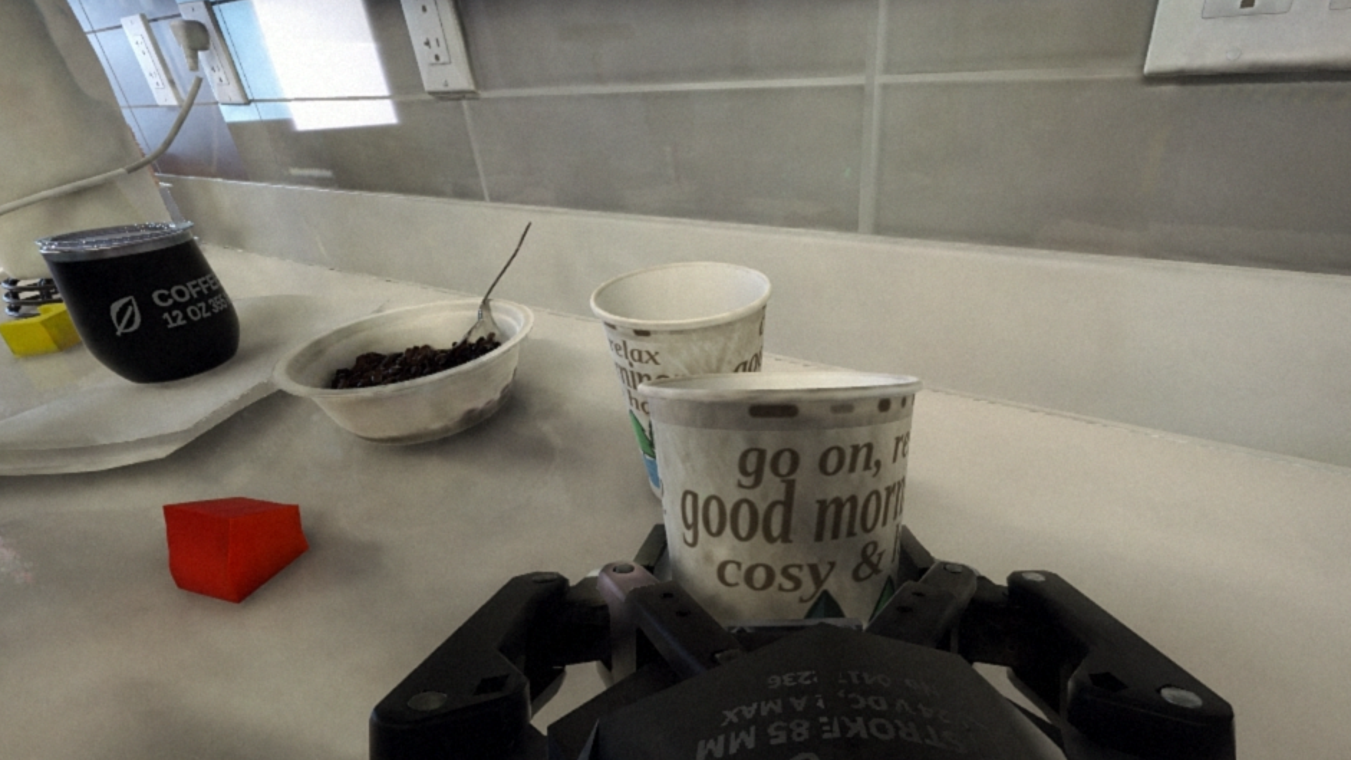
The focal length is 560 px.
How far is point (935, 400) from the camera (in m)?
0.40
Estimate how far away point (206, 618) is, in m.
0.25
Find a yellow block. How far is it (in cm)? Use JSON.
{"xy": [61, 336], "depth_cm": 53.3}
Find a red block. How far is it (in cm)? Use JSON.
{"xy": [206, 565], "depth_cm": 25.4}
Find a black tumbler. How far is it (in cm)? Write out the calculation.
Pixel: (150, 339)
Opposite edges: (120, 244), (183, 379)
Apparent size = sqrt((183 - 120)^2 + (379 - 244)^2) = 149 px
Actual size: about 10.9 cm
Depth = focal length * actual size / apparent size = 560 * 10.9 / 149 = 41.0 cm
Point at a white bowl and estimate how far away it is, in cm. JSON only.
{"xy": [478, 395], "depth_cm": 37.0}
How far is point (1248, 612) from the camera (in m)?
0.23
